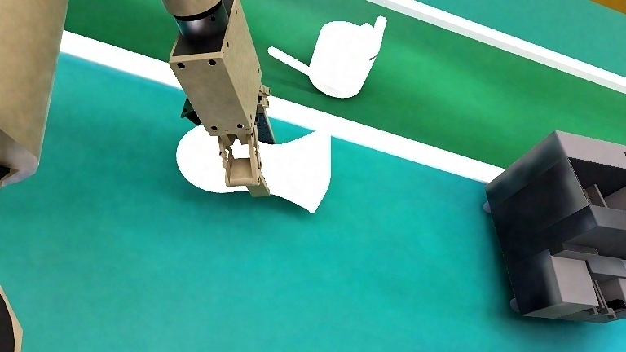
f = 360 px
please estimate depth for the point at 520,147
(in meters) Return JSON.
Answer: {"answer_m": 0.665}
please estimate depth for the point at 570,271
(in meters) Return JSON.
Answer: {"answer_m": 0.401}
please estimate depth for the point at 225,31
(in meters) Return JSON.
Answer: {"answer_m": 0.265}
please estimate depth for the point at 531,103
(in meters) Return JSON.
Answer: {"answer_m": 0.754}
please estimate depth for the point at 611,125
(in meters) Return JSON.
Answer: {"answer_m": 0.789}
